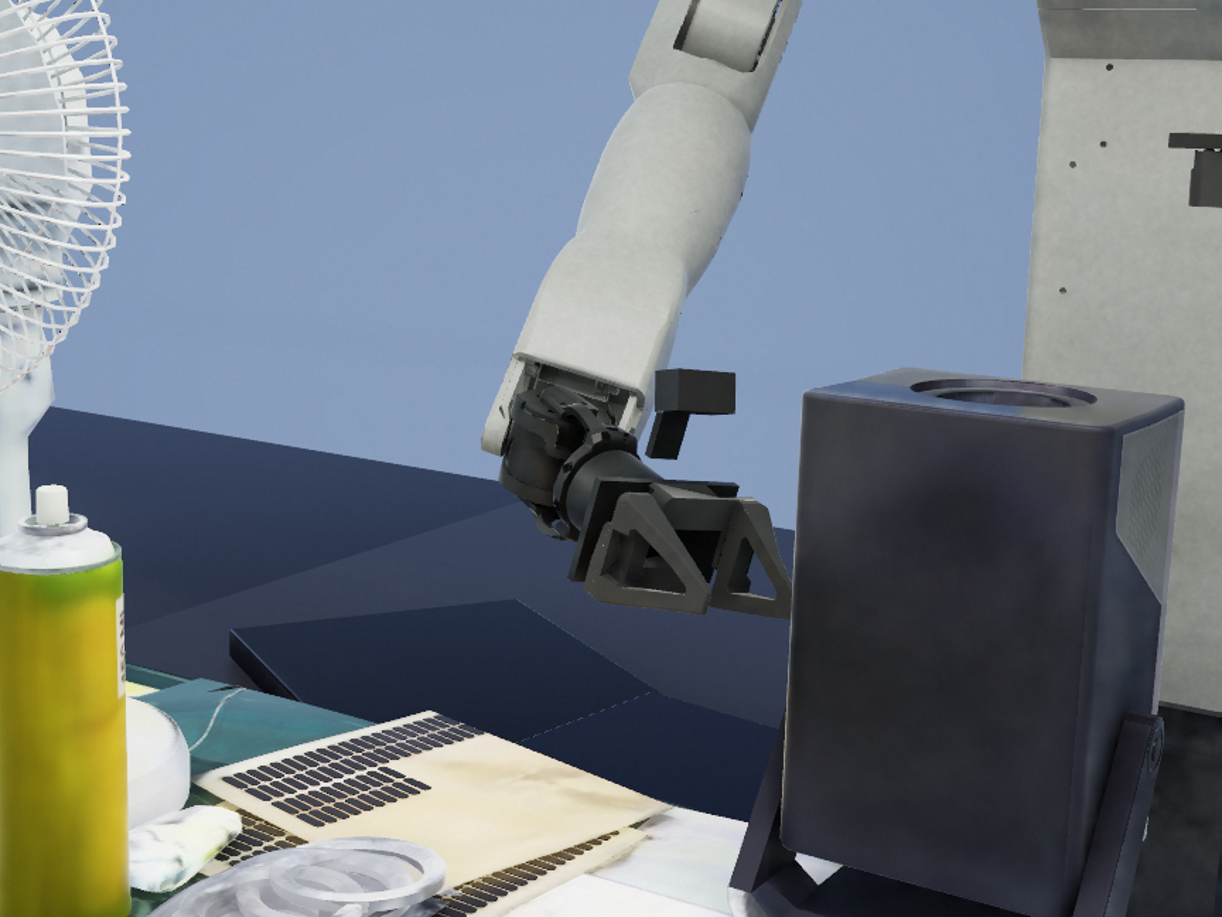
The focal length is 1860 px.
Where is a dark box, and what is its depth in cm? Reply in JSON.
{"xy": [1034, 695], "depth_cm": 80.7}
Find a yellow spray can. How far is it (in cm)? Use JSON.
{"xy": [36, 654], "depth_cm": 85.5}
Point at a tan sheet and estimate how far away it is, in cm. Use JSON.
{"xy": [299, 788], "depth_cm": 105.7}
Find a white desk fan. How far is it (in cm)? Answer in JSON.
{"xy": [17, 153], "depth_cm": 80.7}
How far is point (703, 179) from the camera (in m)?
1.299
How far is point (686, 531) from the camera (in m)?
1.116
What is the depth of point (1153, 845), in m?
1.175
